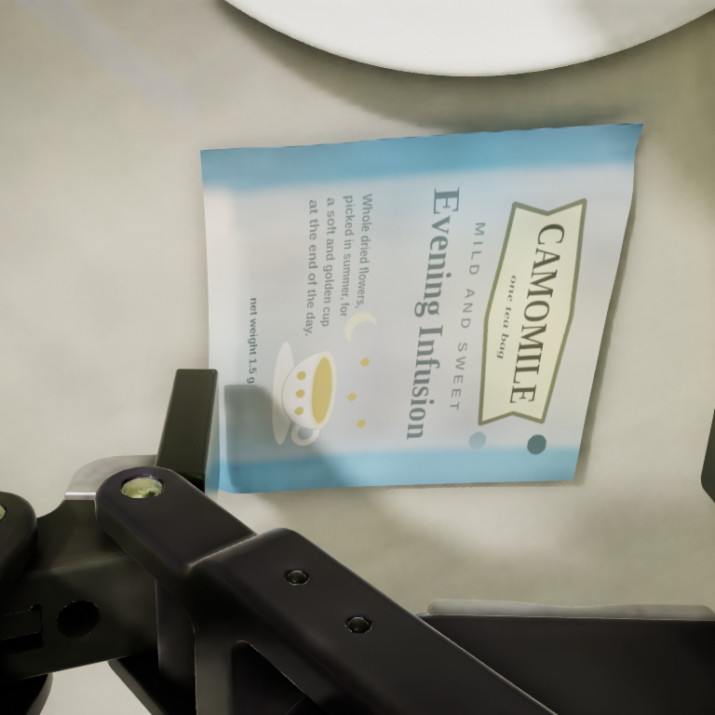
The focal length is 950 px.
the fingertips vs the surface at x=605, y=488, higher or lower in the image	Higher
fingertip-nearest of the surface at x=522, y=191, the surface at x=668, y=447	The surface at x=522, y=191
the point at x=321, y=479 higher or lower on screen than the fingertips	Lower
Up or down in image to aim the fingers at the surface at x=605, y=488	Down
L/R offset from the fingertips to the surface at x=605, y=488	Right 40 mm
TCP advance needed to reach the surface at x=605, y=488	21 mm
